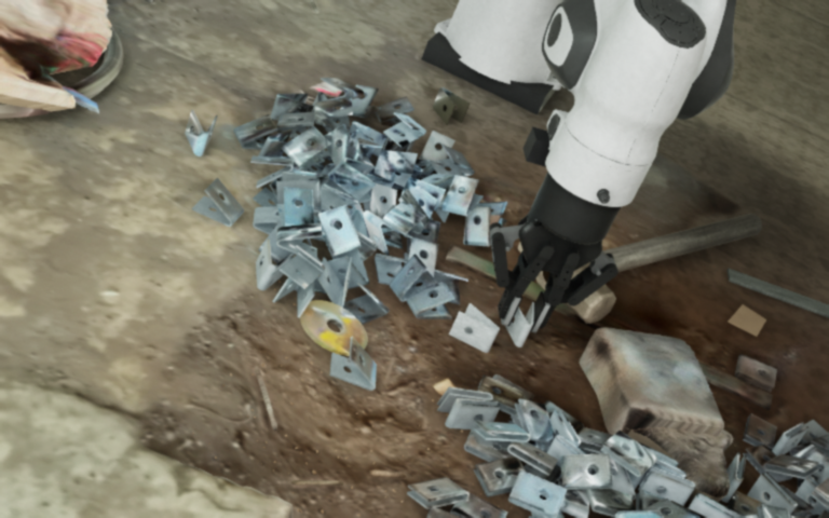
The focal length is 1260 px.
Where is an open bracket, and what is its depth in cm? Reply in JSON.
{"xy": [383, 162], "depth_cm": 136.2}
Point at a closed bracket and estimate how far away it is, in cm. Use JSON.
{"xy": [787, 465], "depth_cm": 119.3}
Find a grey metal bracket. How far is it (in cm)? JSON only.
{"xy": [517, 332], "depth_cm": 123.9}
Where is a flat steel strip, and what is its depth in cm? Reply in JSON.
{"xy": [759, 395], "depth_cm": 131.5}
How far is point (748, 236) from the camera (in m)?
1.52
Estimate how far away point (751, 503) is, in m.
1.15
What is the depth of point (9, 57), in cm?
121.3
